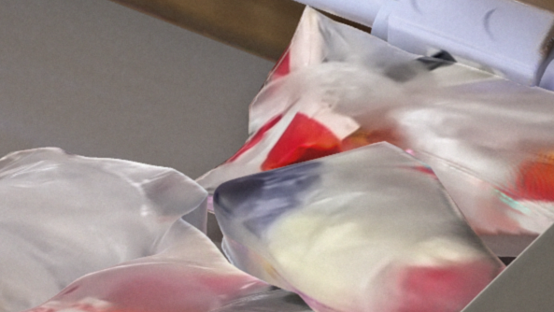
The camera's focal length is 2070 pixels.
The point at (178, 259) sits 104.3 cm from the camera.
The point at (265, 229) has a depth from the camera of 107.6 cm.
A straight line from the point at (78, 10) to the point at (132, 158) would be 14.0 cm long.
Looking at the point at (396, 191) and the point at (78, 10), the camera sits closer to the point at (396, 191).
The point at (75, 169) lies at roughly 113.1 cm from the camera.
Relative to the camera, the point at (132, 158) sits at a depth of 124.2 cm.
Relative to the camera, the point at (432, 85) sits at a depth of 117.3 cm.
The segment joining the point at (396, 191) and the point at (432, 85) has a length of 10.3 cm.
